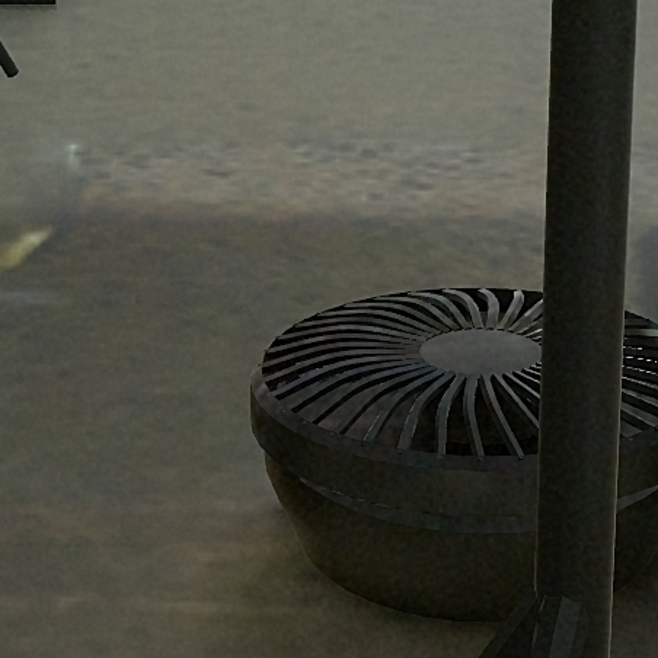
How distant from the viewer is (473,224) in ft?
6.57

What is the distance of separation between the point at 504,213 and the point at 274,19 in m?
0.27

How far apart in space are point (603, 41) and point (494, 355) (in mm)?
656

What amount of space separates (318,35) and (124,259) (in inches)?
11.29

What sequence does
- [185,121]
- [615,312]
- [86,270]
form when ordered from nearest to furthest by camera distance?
[615,312] → [86,270] → [185,121]

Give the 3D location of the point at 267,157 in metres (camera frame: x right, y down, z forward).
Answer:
(-0.034, -0.093, 2.070)

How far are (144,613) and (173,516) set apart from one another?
80 mm

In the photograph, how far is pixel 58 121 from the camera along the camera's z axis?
2108 millimetres

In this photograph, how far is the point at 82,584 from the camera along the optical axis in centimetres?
171.0

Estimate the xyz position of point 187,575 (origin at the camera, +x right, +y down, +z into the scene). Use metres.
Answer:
(-0.064, 0.111, 1.716)

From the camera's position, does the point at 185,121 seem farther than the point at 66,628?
Yes

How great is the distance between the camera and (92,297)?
6.353 feet

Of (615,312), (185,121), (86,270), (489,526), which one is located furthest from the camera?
(185,121)

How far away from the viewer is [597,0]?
1.05m

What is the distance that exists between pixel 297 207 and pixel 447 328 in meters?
0.30

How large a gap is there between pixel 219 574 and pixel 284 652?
0.07 meters

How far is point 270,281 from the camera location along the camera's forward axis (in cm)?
195.1

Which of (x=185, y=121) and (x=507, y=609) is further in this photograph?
(x=185, y=121)

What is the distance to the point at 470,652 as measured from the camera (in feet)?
5.46

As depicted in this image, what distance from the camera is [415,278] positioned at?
195.3 cm

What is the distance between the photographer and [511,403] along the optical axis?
1.66m

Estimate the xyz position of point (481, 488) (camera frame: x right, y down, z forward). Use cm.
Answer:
(6.5, 6.8, 162.6)
